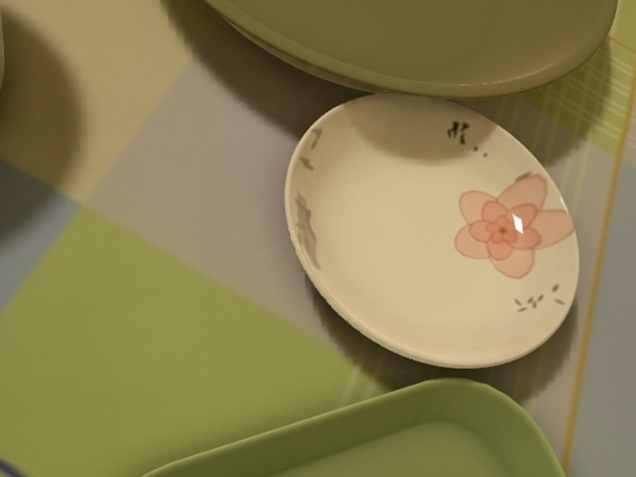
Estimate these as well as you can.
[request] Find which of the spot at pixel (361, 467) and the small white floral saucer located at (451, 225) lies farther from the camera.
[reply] small white floral saucer located at (451, 225)
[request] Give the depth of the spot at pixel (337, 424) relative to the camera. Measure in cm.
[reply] 18.0
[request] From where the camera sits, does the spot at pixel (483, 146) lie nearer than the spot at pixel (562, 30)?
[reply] Yes.
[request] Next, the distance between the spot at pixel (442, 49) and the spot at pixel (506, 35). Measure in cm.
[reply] 3.6
